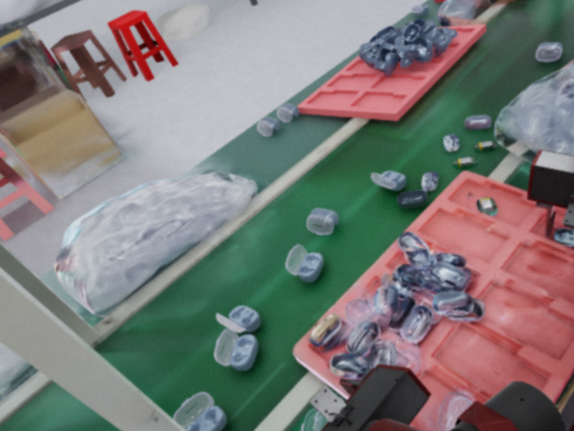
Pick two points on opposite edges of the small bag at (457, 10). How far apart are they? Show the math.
Real span: about 15.7 cm
Opposite edges: (439, 10), (486, 10)
Span in the image = 486 - 439 = 47 px
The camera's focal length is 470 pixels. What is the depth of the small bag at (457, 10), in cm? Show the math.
Distance = focal length * real span / span in the image = 470 * 15.7 / 47 = 157.0 cm
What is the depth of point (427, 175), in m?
1.045
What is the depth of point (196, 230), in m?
1.040
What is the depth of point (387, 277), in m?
0.799
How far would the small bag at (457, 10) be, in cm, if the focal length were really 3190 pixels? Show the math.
Distance = focal length * real span / span in the image = 3190 * 15.7 / 47 = 1065.6 cm
